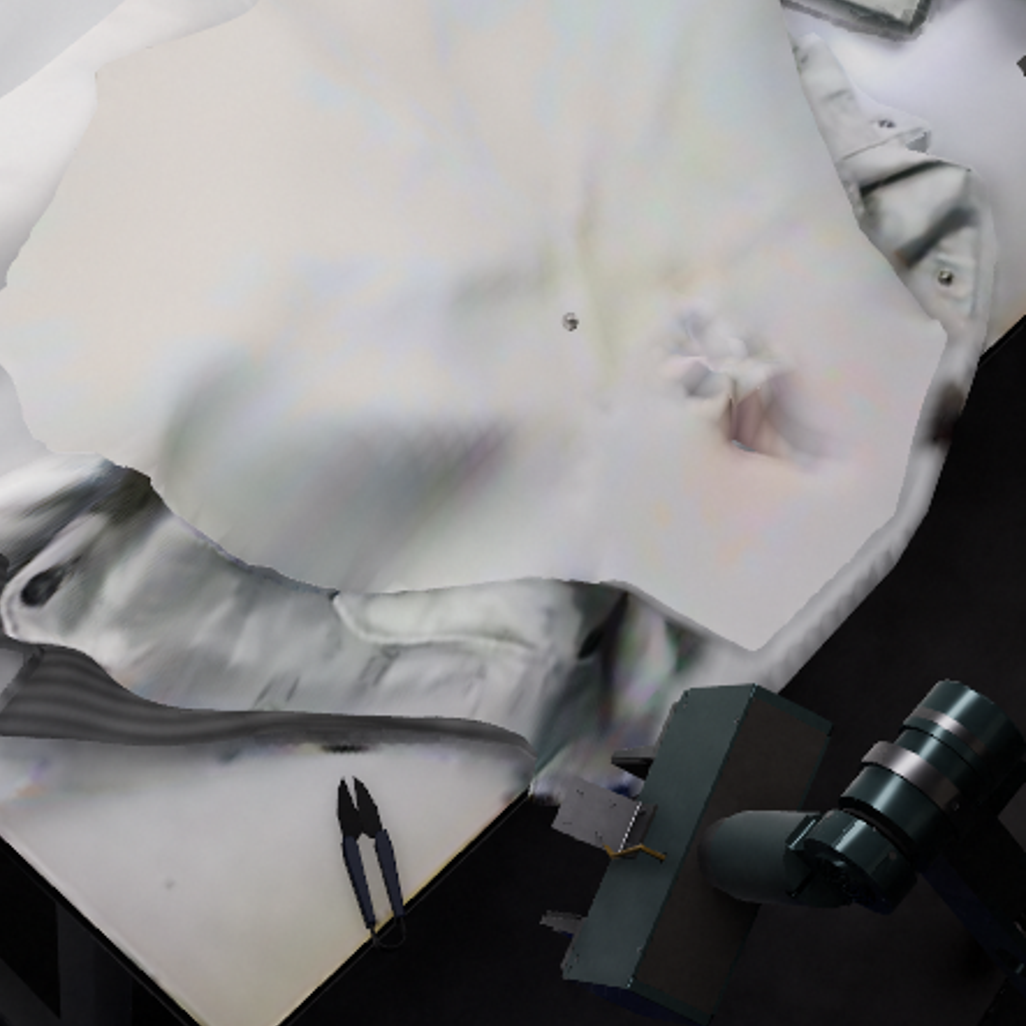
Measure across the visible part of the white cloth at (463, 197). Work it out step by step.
Physical size ≈ 51.9 cm
Opposite edges: (148, 48), (919, 412)
Size in the image = sqrt((919 - 148)^2 + (412 - 48)^2) = 853 px
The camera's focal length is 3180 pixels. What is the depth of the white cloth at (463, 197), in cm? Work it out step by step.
Depth = focal length * physical size / size in the image = 3180 * 51.9 / 853 = 193.5 cm
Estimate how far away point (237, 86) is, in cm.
181.2
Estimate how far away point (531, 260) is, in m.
1.864
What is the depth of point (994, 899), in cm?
131.3
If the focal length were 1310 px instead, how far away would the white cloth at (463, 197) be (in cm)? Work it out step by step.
Depth = focal length * physical size / size in the image = 1310 * 51.9 / 853 = 79.7 cm
